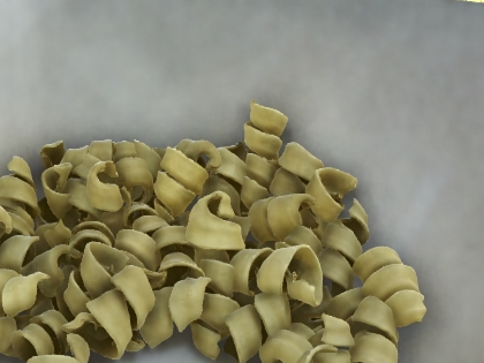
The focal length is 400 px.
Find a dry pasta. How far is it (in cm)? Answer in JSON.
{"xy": [267, 281], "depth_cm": 14.0}
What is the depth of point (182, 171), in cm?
16.1
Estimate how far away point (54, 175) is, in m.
0.153
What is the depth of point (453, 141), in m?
0.142
